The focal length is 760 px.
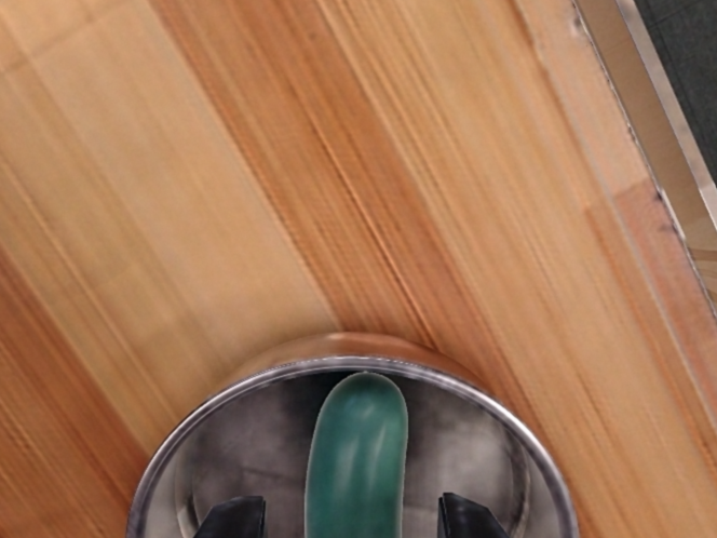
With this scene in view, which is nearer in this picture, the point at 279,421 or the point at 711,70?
the point at 279,421

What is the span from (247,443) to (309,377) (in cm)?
2.4

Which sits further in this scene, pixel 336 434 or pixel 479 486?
pixel 479 486

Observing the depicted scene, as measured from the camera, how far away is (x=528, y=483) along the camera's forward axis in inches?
7.49

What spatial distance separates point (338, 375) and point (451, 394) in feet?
0.092

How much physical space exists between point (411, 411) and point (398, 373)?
0.036 metres

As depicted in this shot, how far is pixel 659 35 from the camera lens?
66.2 cm

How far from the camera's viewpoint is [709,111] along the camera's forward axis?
68.1 cm

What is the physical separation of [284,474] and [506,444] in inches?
2.21

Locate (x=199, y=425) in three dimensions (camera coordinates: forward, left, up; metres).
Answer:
(0.157, 0.033, -0.032)

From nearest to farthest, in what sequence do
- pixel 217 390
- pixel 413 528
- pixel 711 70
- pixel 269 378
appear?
pixel 269 378, pixel 217 390, pixel 413 528, pixel 711 70

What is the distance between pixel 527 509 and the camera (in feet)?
0.630

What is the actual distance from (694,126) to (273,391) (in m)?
0.616

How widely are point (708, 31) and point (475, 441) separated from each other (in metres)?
0.600

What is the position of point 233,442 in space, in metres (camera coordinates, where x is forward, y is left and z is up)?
(0.189, 0.031, -0.043)

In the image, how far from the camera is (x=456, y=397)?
0.186m

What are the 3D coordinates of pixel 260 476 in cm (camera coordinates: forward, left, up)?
(19.2, 2.5, -5.2)

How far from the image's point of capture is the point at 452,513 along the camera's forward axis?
0.524 ft

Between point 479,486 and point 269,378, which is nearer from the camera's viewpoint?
point 269,378

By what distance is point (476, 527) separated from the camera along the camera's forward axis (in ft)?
0.508

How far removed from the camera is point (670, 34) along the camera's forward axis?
2.170ft

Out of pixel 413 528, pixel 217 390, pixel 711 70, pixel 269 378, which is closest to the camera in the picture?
pixel 269 378

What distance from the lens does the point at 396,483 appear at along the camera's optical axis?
17.0 centimetres
